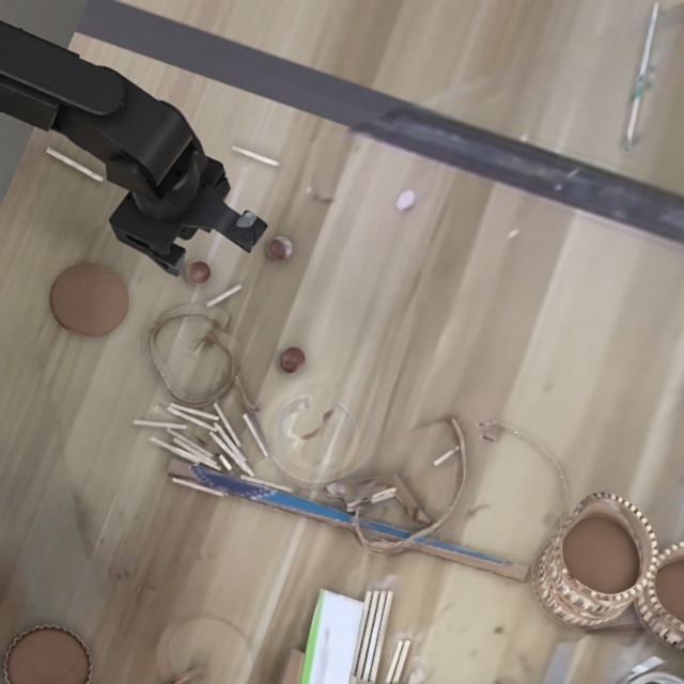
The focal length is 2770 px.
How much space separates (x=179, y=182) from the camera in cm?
246.5

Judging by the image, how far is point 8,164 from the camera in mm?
3480

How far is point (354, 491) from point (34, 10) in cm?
120.6

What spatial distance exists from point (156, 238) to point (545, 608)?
0.495m

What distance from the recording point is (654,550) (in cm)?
249.6

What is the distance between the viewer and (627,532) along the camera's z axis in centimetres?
254.4

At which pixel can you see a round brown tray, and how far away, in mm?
(42, 662), 2494 mm

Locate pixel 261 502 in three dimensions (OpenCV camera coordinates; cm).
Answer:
(-7.5, 14.9, 257.0)

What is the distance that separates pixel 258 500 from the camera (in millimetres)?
2567

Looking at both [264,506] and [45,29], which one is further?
[45,29]

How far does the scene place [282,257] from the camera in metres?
2.650

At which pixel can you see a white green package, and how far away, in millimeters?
(332, 663), 2504 millimeters

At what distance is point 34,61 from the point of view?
240.8 cm

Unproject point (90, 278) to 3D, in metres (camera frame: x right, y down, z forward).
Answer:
(-0.239, -0.060, 2.633)

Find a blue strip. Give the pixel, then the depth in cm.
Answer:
(176, 471), 257.3 cm

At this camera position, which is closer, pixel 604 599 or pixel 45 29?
pixel 604 599

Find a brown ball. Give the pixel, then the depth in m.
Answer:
(199, 271), 2.630 m

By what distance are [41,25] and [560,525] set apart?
1.268 metres

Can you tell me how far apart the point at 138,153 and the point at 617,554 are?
57.2 centimetres

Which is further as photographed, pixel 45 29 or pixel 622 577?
pixel 45 29

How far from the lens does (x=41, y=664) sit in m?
2.493
